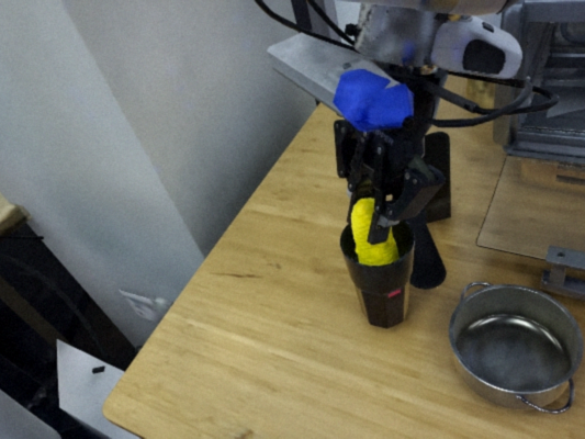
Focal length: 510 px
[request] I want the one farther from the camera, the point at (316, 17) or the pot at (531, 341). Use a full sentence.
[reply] In terms of distance to the camera, between the point at (316, 17) and the pot at (531, 341) the larger belongs to the point at (316, 17).
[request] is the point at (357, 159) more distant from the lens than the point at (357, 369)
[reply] No
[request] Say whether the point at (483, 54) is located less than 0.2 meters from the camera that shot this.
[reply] No
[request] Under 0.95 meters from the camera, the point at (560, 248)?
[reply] Yes
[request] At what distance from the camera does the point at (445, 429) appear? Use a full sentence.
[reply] In this image, the depth of the point at (445, 429) is roughly 0.515 meters.
